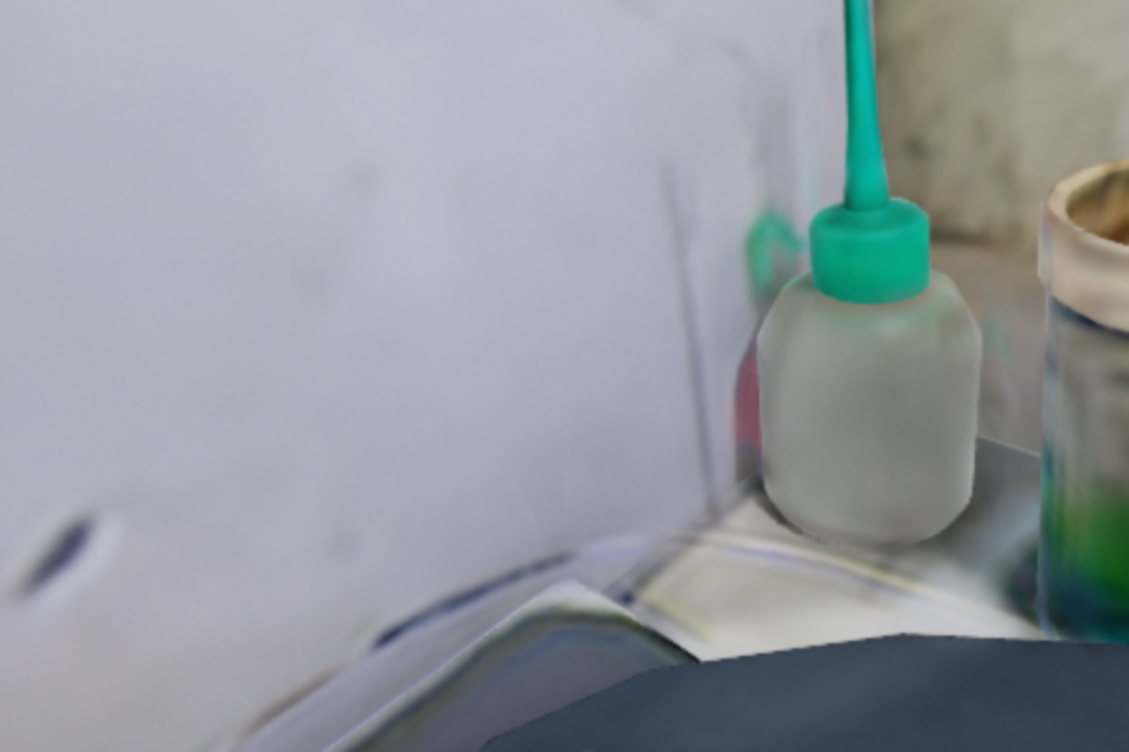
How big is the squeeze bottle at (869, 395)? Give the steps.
True span: about 5.5 cm
Endpoints: (869, 303), (869, 546)
Span in pixels = 546 - 303 = 243 px
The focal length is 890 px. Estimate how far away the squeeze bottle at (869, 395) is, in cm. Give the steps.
Depth = focal length * true span / span in pixels = 890 * 5.5 / 243 = 20.1 cm
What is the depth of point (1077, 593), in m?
0.16
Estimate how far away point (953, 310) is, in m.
0.19
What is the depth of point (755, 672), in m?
0.15
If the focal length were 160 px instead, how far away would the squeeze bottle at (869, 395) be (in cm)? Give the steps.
Depth = focal length * true span / span in pixels = 160 * 5.5 / 243 = 3.6 cm
